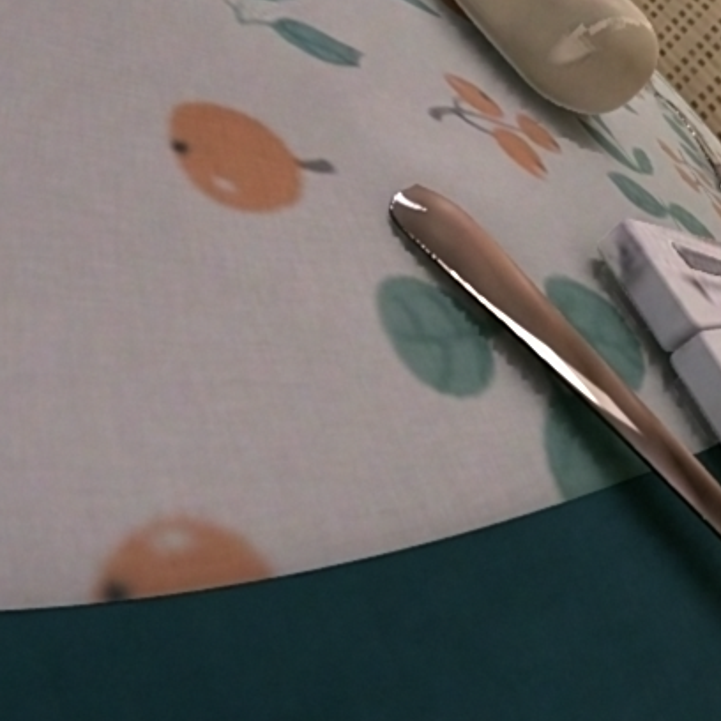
| the metal spoon at 442,218 distance to camera | 108 mm |
| the cream squeeze bottle at 576,48 ↔ the spot at 290,265 distance | 143 mm |
| excess range of the cream squeeze bottle at 576,48 relative to the spot at 379,402 | 91 mm |
| depth reading for the spot at 320,324 | 83 mm |
| the spot at 290,265 distance from lens | 86 mm |
